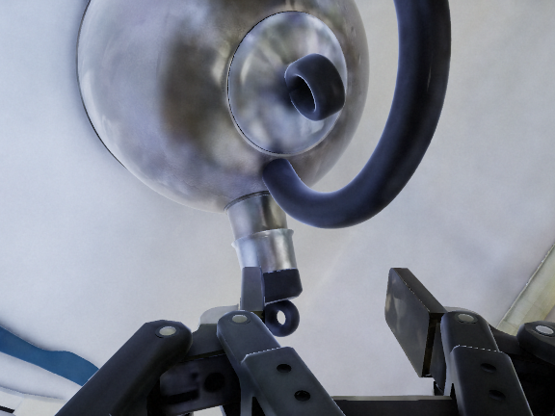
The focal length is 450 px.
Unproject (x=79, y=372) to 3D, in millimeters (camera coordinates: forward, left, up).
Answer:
(379, 167, -139)

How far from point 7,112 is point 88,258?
0.123m

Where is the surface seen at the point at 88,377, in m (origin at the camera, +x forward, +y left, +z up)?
(0.384, 0.162, -0.146)

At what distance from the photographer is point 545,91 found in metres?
0.432

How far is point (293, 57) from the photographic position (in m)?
0.237

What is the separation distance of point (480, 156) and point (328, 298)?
0.206m

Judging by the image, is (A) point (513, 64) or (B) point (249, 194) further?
(A) point (513, 64)

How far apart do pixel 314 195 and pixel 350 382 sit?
0.907ft

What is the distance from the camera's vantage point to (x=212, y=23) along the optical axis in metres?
0.226

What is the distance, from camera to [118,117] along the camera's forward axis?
0.253 metres

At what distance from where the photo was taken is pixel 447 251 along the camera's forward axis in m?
0.429

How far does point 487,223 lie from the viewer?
1.376ft

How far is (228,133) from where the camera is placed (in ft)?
0.796

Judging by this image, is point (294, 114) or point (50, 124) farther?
point (50, 124)

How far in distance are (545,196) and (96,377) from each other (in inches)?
16.27

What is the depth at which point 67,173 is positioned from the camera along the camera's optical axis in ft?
1.085

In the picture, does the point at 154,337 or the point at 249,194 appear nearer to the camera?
the point at 154,337
